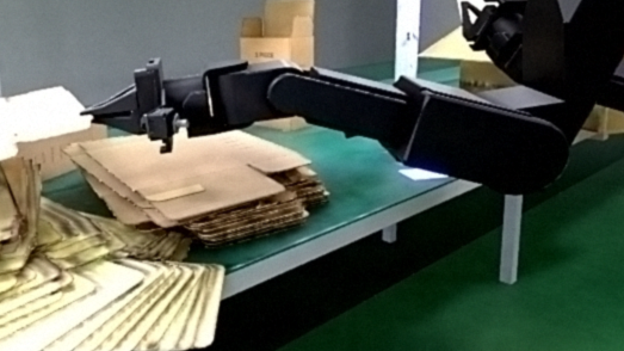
Of the white post at pixel x=408, y=39 and the spot at x=94, y=173, the more distant from the viewpoint is the white post at pixel x=408, y=39.
Of the spot at x=280, y=294 and the spot at x=569, y=37, the more distant from the viewpoint is the spot at x=280, y=294.
Of the spot at x=277, y=244 and the spot at x=49, y=216, the more distant from the viewpoint is the spot at x=277, y=244.
